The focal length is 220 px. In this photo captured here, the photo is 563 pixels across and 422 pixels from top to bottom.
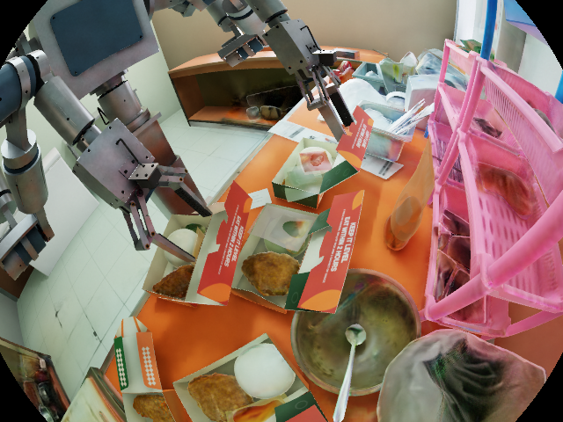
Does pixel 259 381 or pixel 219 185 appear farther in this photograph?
pixel 219 185

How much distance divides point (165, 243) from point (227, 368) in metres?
0.223

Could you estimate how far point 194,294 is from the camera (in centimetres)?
30.8

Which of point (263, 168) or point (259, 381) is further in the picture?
point (263, 168)

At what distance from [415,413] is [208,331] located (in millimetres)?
330

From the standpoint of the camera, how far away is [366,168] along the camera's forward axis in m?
0.508

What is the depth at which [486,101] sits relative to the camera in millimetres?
364

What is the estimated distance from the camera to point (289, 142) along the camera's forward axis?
2.022ft

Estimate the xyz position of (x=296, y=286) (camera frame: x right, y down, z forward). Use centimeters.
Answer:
(2.0, 10.6, 29.2)

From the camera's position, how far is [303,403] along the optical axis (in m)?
0.190

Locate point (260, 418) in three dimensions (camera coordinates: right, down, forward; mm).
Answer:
(-27, 270, 190)

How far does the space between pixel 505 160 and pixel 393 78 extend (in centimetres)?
58.2

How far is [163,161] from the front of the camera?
0.583 metres

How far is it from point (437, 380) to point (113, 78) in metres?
0.815

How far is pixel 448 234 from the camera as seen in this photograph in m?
0.321

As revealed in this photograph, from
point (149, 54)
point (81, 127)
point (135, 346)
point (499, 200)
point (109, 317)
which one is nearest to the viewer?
point (81, 127)

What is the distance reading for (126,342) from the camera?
10.46 inches
